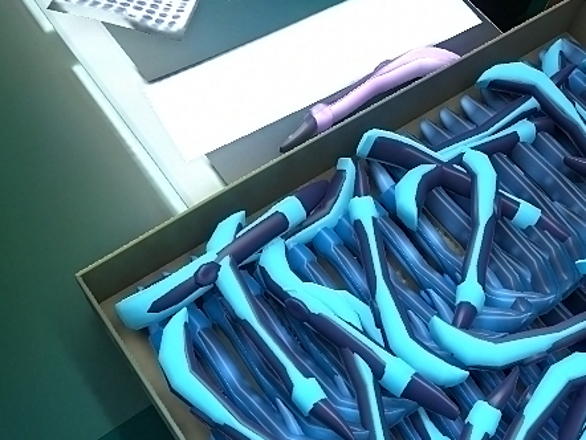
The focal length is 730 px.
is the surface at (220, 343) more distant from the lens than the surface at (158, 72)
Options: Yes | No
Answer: No
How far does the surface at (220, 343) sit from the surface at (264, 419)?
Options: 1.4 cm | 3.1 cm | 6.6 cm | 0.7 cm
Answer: 6.6 cm
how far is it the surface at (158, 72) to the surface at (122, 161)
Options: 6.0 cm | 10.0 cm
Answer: 10.0 cm
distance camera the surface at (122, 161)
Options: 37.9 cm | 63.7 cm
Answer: 63.7 cm
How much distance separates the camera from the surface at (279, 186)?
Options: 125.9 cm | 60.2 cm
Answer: 60.2 cm
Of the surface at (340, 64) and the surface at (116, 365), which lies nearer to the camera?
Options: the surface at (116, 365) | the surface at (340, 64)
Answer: the surface at (116, 365)
